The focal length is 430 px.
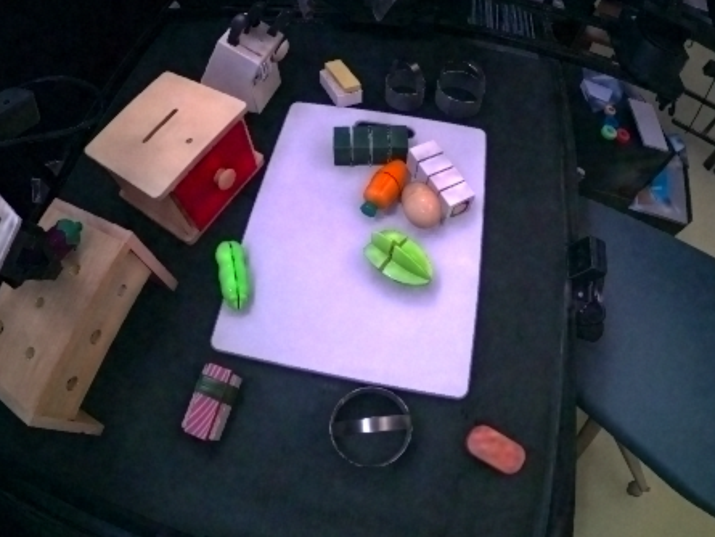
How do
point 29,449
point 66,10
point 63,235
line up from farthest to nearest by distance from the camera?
point 66,10, point 29,449, point 63,235

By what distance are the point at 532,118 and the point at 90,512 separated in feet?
2.58

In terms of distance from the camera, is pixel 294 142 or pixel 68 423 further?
pixel 294 142

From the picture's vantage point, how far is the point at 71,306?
33.1cm

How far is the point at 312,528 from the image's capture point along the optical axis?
1.214 feet

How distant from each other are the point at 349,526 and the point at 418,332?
0.21 metres

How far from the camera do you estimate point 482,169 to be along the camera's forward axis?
0.53m

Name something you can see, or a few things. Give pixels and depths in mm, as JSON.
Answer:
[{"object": "wooden bench", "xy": [81, 311], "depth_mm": 329}, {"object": "wooden box", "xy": [183, 124], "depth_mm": 437}, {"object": "small dark biscuit cutter", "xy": [391, 81], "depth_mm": 590}]

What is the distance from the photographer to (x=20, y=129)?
0.788 ft

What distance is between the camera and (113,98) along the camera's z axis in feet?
2.02

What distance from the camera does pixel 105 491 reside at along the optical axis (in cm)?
37.3

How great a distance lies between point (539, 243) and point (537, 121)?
0.699ft

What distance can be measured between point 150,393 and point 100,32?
1.927 feet

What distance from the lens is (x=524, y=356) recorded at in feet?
1.46

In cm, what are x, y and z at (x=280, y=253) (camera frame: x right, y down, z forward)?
(-8.7, -1.8, 48.4)

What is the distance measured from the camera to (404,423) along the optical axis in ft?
1.16

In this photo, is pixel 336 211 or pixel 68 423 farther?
pixel 336 211

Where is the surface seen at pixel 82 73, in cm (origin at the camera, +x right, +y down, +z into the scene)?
(-43.4, -32.3, 54.5)
